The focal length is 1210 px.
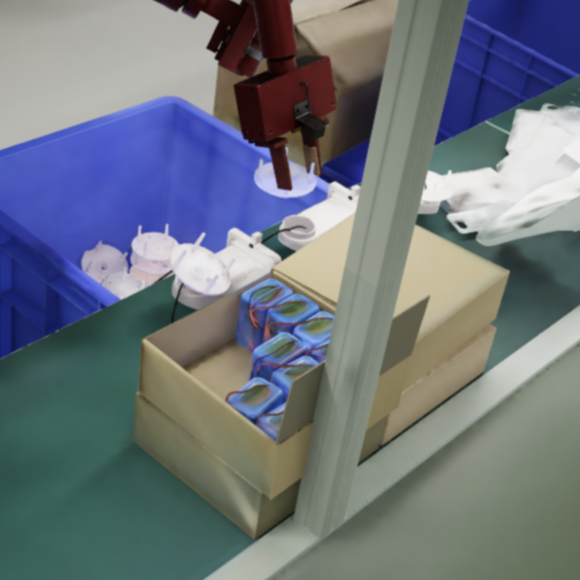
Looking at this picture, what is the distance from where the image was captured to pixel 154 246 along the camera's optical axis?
7.096 feet

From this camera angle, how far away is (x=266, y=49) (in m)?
1.534

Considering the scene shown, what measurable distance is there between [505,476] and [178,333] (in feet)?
1.367

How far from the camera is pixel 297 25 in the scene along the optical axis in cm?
287.8

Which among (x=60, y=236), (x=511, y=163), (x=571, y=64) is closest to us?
(x=511, y=163)

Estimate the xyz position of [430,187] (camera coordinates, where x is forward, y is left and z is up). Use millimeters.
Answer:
(1776, -207, 151)

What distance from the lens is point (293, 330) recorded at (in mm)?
1341

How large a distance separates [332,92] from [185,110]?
57.6cm

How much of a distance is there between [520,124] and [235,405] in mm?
1021

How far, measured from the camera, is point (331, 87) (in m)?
1.606

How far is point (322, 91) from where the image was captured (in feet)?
5.231

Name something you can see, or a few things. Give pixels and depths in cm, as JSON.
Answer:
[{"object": "round white cover", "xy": [208, 267], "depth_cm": 153.6}, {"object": "open cardboard box", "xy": [200, 356], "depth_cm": 137.6}]

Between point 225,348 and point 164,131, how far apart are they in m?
0.864

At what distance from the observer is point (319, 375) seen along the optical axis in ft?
3.832

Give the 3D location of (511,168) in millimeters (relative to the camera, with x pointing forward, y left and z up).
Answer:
(1937, -356, 195)

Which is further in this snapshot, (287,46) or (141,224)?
(141,224)

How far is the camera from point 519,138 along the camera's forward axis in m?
2.022

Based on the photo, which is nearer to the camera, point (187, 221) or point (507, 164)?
point (507, 164)
